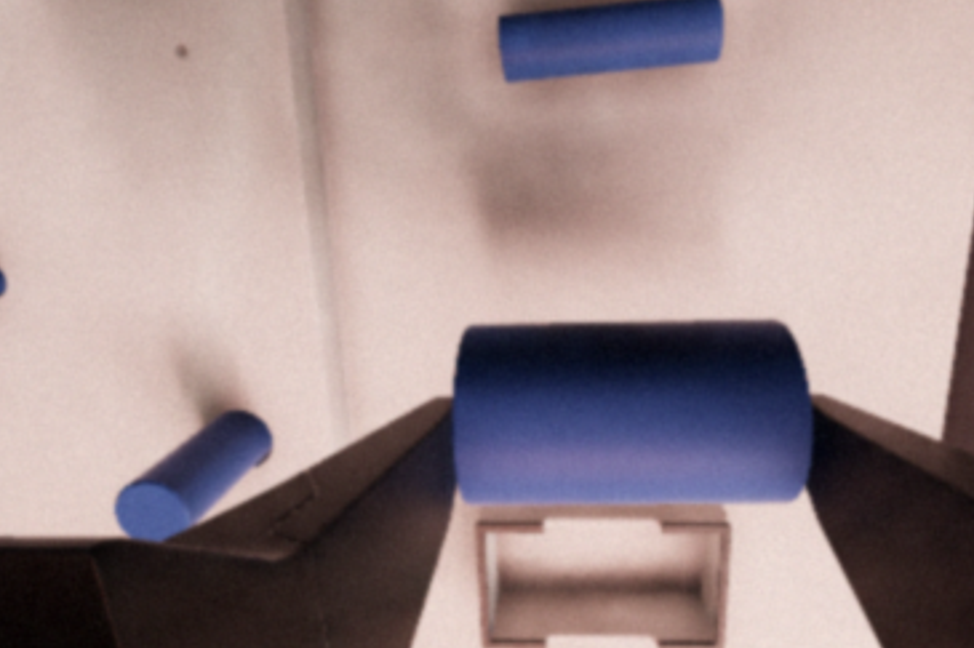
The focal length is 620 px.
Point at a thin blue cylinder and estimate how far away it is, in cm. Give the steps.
Pixel: (607, 36)
Opposite edges: (499, 48), (722, 26)
Apparent size = sqrt((722 - 499)^2 + (48 - 26)^2) = 224 px
Real size: about 4.9 cm
Distance from the camera = focal length * real size / apparent size = 620 * 4.9 / 224 = 13.6 cm
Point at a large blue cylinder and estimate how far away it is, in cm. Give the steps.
Pixel: (513, 430)
Opposite edges: (451, 414), (810, 411)
Apparent size = sqrt((810 - 451)^2 + (414 - 411)^2) = 359 px
Real size: about 5.7 cm
Distance from the camera = focal length * real size / apparent size = 620 * 5.7 / 359 = 9.8 cm
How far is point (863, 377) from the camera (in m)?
0.168
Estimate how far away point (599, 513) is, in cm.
16.3
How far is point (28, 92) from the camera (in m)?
0.143
